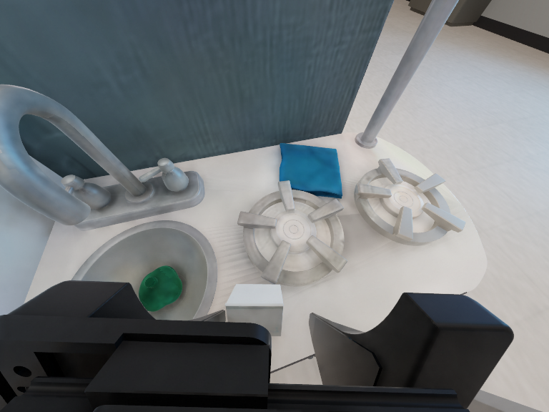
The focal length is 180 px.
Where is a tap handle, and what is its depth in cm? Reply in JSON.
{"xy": [180, 182], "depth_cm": 23.4}
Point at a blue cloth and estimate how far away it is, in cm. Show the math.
Position in the image: (297, 162)
Endpoints: (279, 167), (340, 173)
Span in the image = √((340 - 279)² + (173 - 167)²) = 61 px
Physical span ≈ 9.9 cm
Distance = focal length × physical span / span in the image = 180 × 9.9 / 61 = 29.2 cm
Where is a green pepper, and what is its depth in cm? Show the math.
Position in the image: (163, 283)
Endpoints: (150, 272), (168, 304)
Span in the image = √((168 - 150)² + (304 - 272)²) = 37 px
Physical span ≈ 4.7 cm
Distance = focal length × physical span / span in the image = 180 × 4.7 / 37 = 22.9 cm
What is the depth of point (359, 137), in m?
0.336
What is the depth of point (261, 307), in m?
0.118
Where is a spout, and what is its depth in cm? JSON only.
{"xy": [12, 169], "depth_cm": 9.9}
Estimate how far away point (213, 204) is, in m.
0.256
